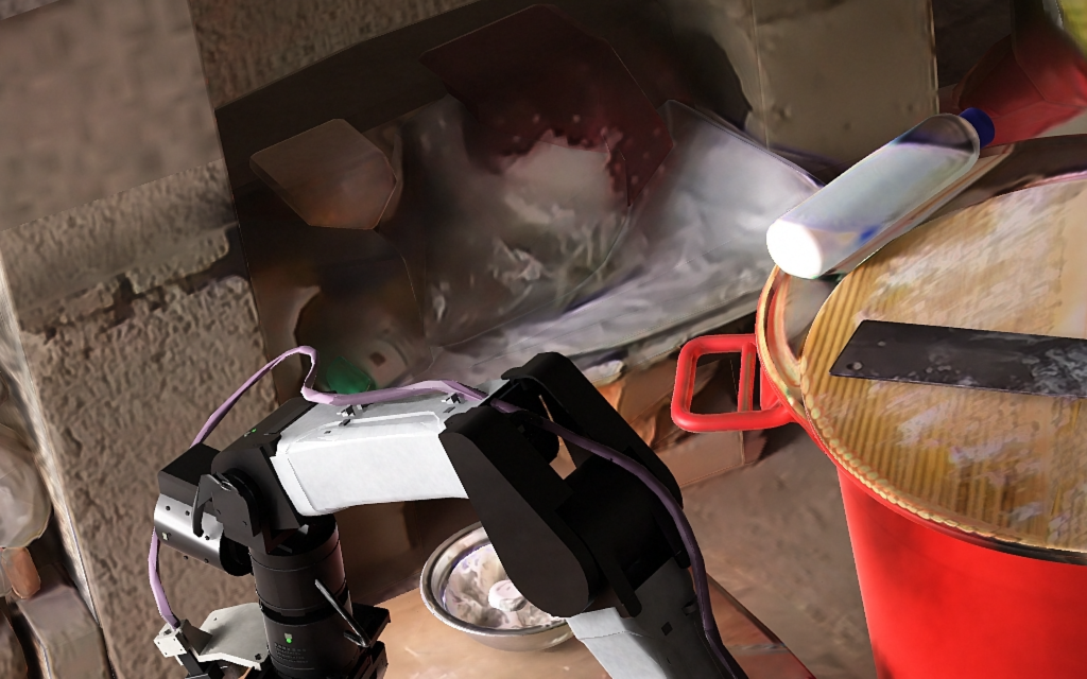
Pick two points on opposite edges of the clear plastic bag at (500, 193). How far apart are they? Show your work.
Actual span ≈ 19.8 cm
Endpoints: (460, 101), (547, 302)
Span in the image = sqrt((547 - 460)^2 + (302 - 101)^2) = 219 px
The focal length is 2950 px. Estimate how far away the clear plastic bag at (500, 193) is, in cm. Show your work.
Depth = focal length * actual span / span in the image = 2950 * 19.8 / 219 = 266.7 cm
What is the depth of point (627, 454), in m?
1.671
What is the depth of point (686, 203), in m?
2.732
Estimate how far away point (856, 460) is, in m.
1.869
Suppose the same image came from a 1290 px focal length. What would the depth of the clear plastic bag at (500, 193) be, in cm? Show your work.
Depth = focal length * actual span / span in the image = 1290 * 19.8 / 219 = 116.6 cm
